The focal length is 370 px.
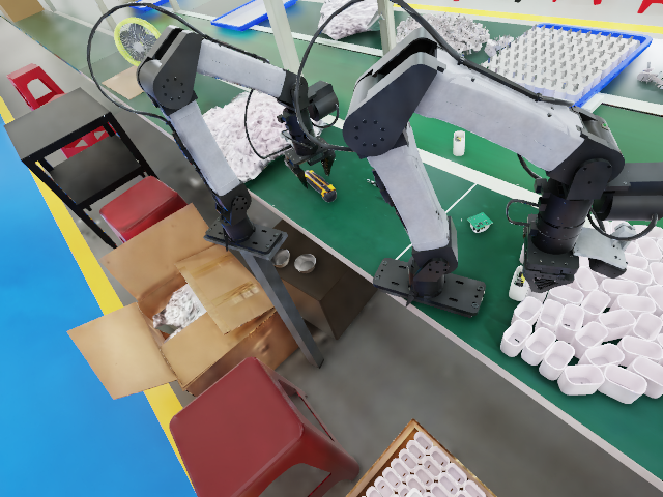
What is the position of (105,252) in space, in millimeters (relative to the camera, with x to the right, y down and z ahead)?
(-1368, 22, 2224)

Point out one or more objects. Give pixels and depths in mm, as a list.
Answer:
- plastic stool (247, 410): 935 mm
- empty white housing (625, 302): 591 mm

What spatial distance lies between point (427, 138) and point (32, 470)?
190.1cm

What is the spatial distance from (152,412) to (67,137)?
1.357 m

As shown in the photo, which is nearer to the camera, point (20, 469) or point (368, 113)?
point (368, 113)

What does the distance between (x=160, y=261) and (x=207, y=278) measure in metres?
0.237

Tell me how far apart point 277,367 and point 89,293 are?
4.087 ft

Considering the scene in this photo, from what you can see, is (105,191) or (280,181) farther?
(105,191)

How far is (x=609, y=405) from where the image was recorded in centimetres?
52.6

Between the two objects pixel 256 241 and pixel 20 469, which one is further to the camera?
pixel 20 469

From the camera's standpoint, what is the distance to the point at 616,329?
1.812ft

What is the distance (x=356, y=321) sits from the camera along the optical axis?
5.096ft

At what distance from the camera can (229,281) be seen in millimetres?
1391

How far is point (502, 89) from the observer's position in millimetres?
384

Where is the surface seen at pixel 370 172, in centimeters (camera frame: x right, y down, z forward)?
(10.3, -20.2, 97.8)

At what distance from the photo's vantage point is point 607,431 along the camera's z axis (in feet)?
1.664

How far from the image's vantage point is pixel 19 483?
4.649 ft

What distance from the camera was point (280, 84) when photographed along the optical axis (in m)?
0.727
